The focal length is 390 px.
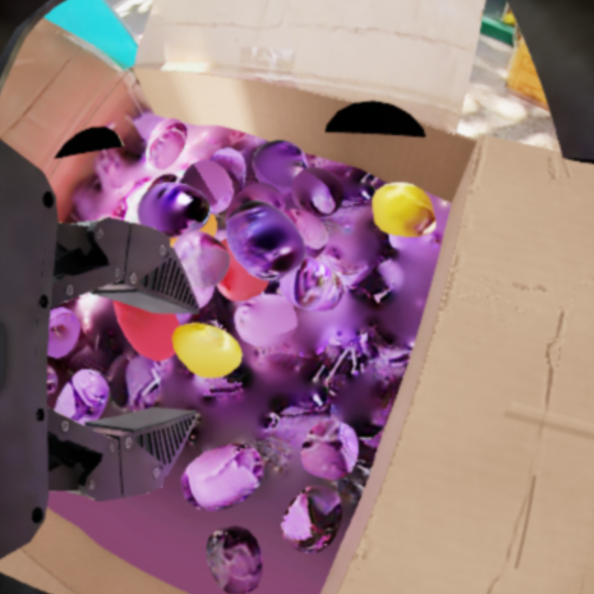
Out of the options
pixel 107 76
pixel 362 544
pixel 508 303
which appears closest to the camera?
pixel 362 544

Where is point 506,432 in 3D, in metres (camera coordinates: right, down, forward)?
(0.094, 0.060, 0.148)

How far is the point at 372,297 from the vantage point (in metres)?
0.26

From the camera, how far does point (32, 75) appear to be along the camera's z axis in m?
0.23

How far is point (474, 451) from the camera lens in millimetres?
149

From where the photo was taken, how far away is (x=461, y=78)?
8.27 inches

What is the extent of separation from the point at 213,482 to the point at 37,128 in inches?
11.56

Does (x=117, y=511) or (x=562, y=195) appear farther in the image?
(x=117, y=511)

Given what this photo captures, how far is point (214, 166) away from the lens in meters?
0.25

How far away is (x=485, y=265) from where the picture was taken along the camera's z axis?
18.2cm

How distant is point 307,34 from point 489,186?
0.17 metres

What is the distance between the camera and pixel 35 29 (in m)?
0.23

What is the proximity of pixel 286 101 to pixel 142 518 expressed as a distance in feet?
1.06

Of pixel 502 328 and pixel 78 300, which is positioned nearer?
pixel 502 328

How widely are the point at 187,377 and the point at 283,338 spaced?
7.6 cm

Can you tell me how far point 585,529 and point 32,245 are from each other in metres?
0.22

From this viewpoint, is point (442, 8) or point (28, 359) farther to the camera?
point (442, 8)

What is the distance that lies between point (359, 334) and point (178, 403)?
132mm

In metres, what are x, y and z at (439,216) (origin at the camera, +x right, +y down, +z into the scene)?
(0.110, -0.064, 0.281)

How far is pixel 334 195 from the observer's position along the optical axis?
258 millimetres

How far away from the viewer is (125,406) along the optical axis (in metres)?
0.23

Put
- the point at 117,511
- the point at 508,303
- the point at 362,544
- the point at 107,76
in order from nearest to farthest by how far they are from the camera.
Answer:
the point at 362,544 < the point at 508,303 < the point at 117,511 < the point at 107,76

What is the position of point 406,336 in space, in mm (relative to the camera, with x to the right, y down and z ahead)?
(72, 26, 248)
